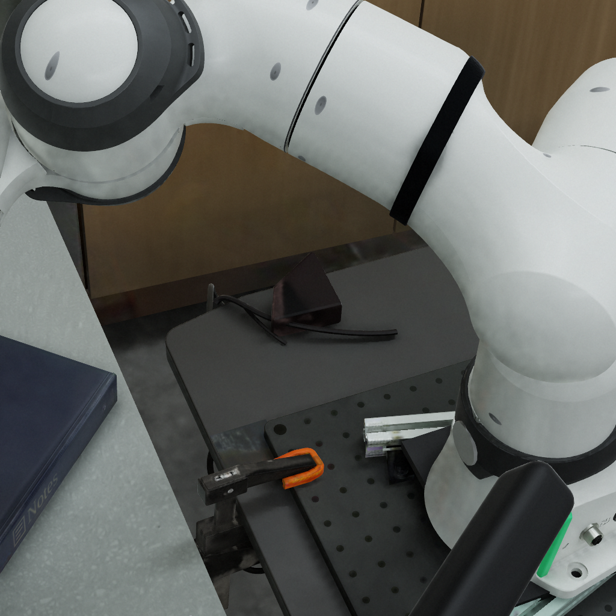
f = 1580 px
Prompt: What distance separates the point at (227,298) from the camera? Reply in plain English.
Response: The camera depth at the point at (227,298) is 1.43 metres.

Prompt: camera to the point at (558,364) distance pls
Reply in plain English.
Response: The distance between the lens and the point at (558,364) is 0.93 metres.

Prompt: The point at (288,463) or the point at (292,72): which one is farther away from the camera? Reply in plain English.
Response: Between the point at (288,463) and the point at (292,72), the more distant from the lens is the point at (288,463).

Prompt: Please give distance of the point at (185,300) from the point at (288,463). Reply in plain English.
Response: Straight-line distance, the point at (185,300) to the point at (288,463): 1.15 metres.

